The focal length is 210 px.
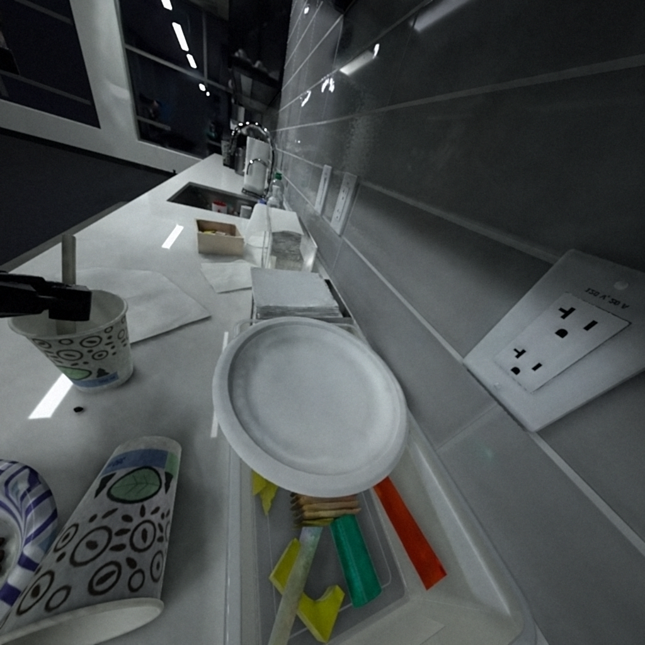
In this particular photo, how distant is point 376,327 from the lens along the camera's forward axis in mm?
340

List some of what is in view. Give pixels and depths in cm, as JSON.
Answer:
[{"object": "white paper plate", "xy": [319, 443], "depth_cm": 21.2}, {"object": "orange-red strip", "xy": [409, 532], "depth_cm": 21.9}, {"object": "yellow block", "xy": [326, 610], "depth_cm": 17.6}, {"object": "napkins", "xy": [315, 297], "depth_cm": 38.4}, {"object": "plastic knife", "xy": [70, 278], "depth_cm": 23.9}]

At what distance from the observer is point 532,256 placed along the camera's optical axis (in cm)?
16.4

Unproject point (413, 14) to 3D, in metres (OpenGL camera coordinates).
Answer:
(0.127, 0.430, -0.299)

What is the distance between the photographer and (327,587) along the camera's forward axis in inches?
8.04

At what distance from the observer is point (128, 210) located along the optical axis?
760mm

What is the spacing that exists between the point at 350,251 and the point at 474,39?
10.90 inches

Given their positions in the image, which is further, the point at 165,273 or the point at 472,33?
the point at 165,273

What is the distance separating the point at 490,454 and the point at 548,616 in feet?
0.316

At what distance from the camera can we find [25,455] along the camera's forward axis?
0.726 ft

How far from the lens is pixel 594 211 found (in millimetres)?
137

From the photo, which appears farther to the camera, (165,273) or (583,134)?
(165,273)

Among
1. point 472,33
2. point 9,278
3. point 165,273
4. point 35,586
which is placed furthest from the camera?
point 165,273

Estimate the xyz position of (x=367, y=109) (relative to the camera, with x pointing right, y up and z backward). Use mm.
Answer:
(84, 397, -400)

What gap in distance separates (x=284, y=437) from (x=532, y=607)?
0.712 feet

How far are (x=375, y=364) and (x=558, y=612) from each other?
0.748 feet

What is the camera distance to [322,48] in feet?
2.178

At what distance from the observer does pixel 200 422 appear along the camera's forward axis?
290mm
